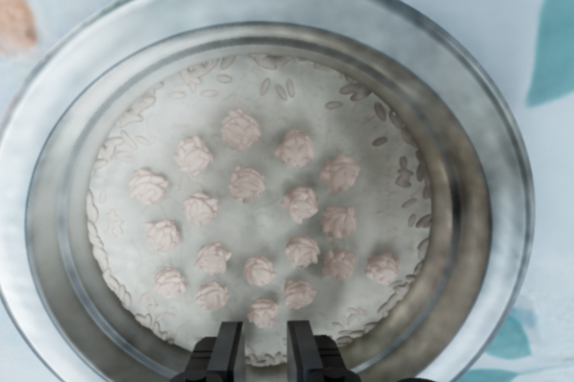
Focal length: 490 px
Prompt: Which gripper-frame move puts the fingers right at pixel <6, 368>?
(A) 4 inches to the left, 1 inch down, 1 inch forward
(B) 4 inches to the right, 1 inch down, 1 inch forward
Response: (A) 4 inches to the left, 1 inch down, 1 inch forward

Prompt: Where's pixel <529, 147> relative to you, gripper frame, all three ways?
(A) 3 inches to the right, 2 inches down, 1 inch forward
(B) 3 inches to the left, 2 inches up, 1 inch forward
(C) 3 inches to the right, 2 inches up, 1 inch forward
(D) 3 inches to the left, 2 inches down, 1 inch forward
Response: (C) 3 inches to the right, 2 inches up, 1 inch forward

Prompt: Is pixel <209, 282> sitting left or right of the fingertips?
(A) right
(B) left
Response: (B) left

Prompt: In the camera's picture, would you move the gripper up or down to point at pixel <209, 282>?
(A) up
(B) down
Response: (A) up

